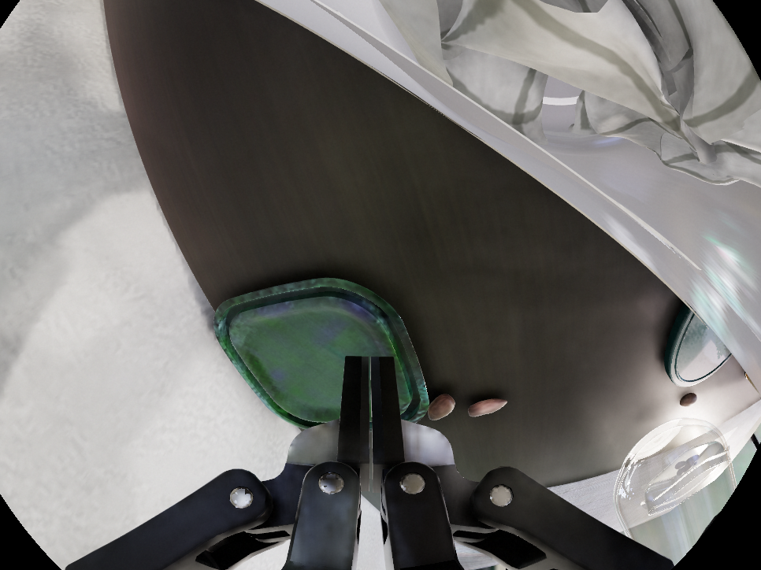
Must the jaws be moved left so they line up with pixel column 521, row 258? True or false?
False

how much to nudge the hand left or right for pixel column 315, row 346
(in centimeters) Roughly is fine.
Left: 2 cm

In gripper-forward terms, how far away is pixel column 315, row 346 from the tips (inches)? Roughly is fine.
Approximately 1 in

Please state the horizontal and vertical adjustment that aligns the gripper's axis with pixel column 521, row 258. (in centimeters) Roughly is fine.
Right: 5 cm; up: 4 cm

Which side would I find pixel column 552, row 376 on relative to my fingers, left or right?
Right

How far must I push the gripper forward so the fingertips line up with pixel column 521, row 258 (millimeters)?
Approximately 17 mm

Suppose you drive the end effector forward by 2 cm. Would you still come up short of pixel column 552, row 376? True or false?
False

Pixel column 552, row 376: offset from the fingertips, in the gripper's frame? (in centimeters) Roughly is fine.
Right: 8 cm; down: 2 cm; forward: 1 cm

